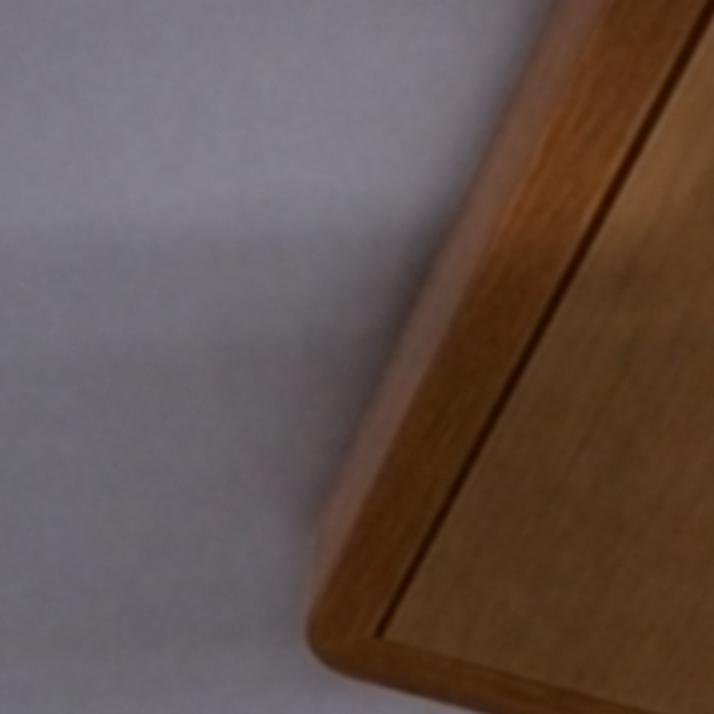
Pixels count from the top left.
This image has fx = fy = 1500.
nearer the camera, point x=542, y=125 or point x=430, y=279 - point x=542, y=125
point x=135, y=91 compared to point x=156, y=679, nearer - point x=135, y=91
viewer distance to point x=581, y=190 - 0.15 metres
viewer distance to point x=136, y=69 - 0.17 metres
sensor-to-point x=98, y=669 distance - 0.23 metres
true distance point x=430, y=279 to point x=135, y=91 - 0.04 metres
